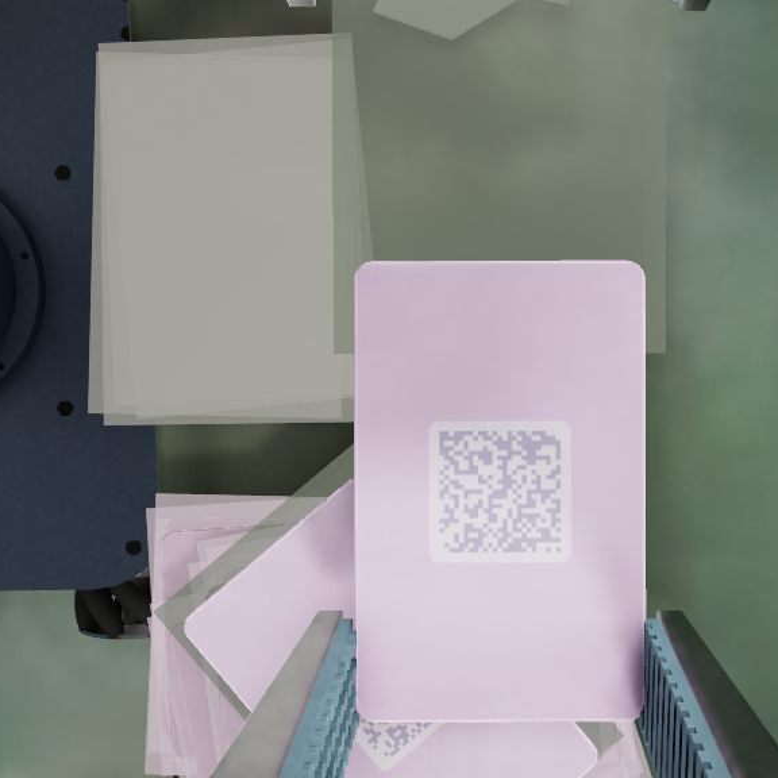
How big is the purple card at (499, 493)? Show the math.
True span ≈ 8.5 cm
Opposite edges: (499, 261), (499, 722)
Span in the image = 722 − 261 = 461 px
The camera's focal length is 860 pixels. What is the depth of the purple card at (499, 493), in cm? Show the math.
Distance = focal length × true span ÷ span in the image = 860 × 8.5 ÷ 461 = 15.9 cm
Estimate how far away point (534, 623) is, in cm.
16.0
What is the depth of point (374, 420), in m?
0.160
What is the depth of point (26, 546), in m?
0.688
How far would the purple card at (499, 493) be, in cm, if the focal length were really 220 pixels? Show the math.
Distance = focal length × true span ÷ span in the image = 220 × 8.5 ÷ 461 = 4.1 cm
